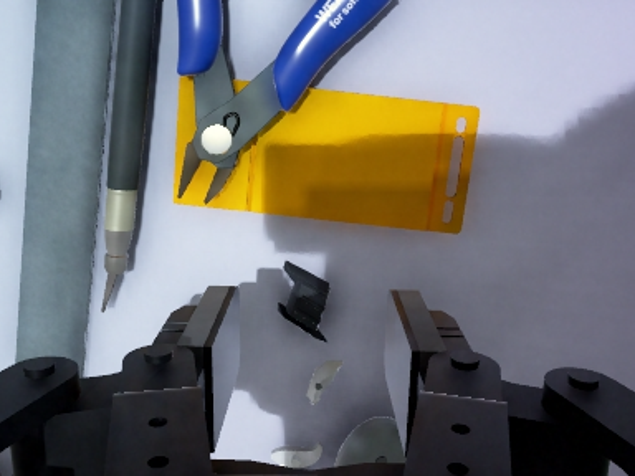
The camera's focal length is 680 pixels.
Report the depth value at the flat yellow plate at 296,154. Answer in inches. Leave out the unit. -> 7.6
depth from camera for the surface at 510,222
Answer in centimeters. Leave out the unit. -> 20.0
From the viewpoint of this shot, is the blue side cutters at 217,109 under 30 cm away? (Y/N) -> Y.
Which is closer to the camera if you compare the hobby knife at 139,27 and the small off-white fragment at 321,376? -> hobby knife
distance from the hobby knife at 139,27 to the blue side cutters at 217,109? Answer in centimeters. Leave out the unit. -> 2.9
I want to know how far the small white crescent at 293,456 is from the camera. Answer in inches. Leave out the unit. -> 8.4
